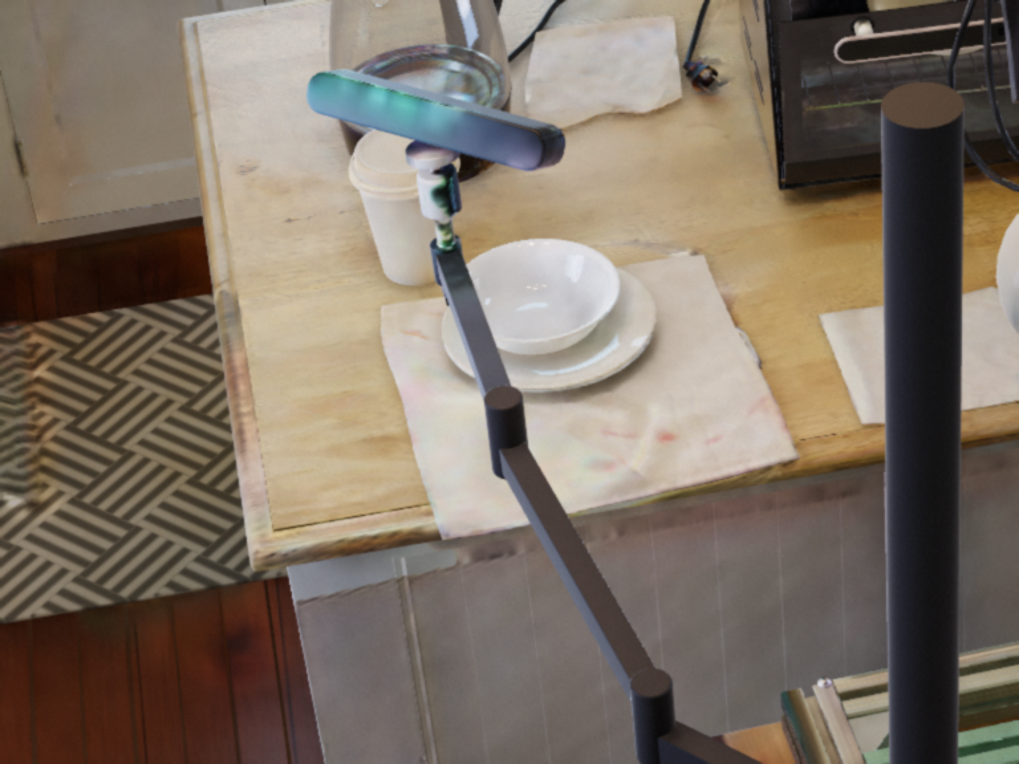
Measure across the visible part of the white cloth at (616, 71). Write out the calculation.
Physical span ≈ 14.0 cm
Edges: (525, 82), (679, 65)
Span in pixels = √((679 − 525)² + (82 − 65)²) = 155 px
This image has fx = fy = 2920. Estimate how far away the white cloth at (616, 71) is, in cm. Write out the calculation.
Distance = focal length × physical span / span in pixels = 2920 × 14.0 / 155 = 263.7 cm
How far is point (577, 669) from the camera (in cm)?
236.9
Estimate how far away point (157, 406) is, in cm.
378.5
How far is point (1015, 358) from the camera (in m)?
2.282
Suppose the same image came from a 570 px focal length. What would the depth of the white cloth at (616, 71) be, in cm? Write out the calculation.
Distance = focal length × physical span / span in pixels = 570 × 14.0 / 155 = 51.5 cm
